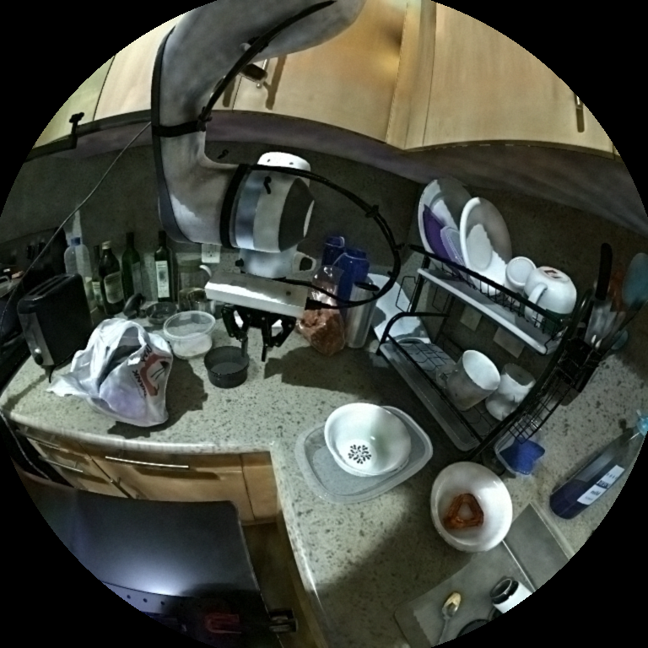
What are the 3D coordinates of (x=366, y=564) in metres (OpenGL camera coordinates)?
(0.059, -0.333, -0.198)

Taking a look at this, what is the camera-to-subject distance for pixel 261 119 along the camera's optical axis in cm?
38.6

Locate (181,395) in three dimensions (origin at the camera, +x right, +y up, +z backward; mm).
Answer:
(-299, -150, -416)

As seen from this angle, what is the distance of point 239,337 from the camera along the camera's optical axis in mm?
409

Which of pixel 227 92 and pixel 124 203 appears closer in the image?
pixel 227 92

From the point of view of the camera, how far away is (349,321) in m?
0.67

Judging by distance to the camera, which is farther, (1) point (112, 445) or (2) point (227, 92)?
(2) point (227, 92)

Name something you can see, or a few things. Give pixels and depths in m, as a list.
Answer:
- white bowl (483, 482): 0.297 m
- white bag (134, 389): 0.272 m
- toaster (65, 317): 0.342 m
- grey bowl (233, 374): 0.450 m

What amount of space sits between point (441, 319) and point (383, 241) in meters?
0.39

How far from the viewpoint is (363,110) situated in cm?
38.8

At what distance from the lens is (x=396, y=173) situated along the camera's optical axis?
0.75m

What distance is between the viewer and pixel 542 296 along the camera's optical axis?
27.9 cm

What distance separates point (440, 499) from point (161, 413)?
0.53 meters

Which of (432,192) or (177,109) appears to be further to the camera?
(432,192)

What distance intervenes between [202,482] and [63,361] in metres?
0.51

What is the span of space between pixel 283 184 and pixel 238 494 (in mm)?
716

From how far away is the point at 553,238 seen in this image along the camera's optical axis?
34.9 centimetres

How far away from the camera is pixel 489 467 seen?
348 mm
